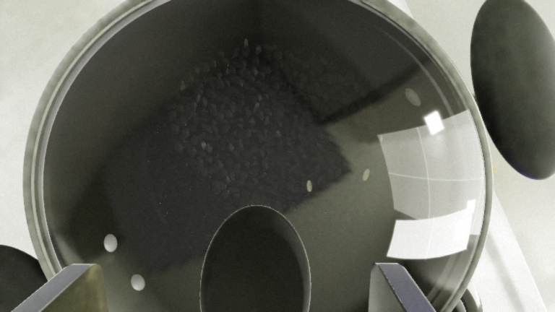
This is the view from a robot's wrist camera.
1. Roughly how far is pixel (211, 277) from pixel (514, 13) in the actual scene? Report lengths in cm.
16.6 cm
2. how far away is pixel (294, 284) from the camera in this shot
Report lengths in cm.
8.9 cm
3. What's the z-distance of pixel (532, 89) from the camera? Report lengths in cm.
12.9 cm
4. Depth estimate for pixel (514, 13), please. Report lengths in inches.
4.9 in
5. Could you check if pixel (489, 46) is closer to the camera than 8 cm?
no
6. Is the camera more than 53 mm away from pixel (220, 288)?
yes
